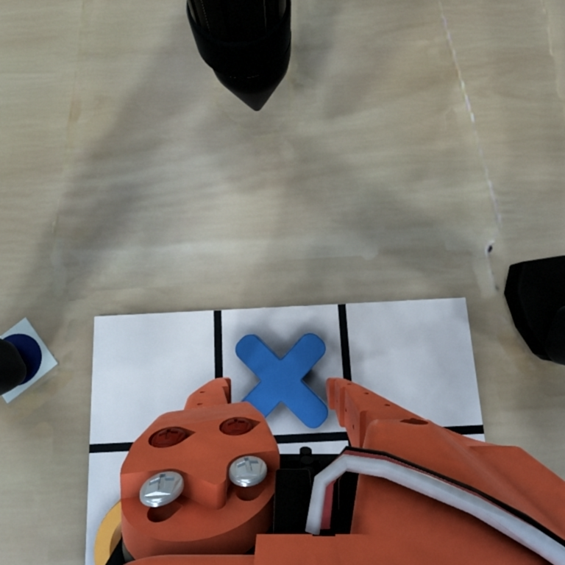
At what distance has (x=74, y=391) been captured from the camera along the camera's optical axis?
0.14 m

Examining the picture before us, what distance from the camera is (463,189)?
0.15 m

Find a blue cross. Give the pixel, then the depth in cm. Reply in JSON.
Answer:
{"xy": [313, 414], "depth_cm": 12.5}

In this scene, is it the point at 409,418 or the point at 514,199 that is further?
the point at 514,199

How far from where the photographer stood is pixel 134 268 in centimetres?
14.6

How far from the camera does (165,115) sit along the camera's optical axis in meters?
0.16

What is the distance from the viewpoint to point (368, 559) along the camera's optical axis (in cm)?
2.5

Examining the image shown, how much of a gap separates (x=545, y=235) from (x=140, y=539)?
0.19 m

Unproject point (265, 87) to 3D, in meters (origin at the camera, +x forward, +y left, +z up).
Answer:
(0.063, 0.004, 0.042)

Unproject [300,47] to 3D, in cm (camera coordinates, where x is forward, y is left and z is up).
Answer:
(16.2, -1.0, 13.0)

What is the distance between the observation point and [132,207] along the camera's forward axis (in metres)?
0.15

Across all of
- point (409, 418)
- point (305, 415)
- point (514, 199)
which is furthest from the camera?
point (514, 199)

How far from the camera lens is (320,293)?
0.14 meters

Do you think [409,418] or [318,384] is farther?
[318,384]

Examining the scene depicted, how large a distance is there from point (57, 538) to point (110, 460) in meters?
0.04

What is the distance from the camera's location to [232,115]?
15.7 cm

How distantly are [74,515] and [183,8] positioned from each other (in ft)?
0.86

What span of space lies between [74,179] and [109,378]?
0.338 ft
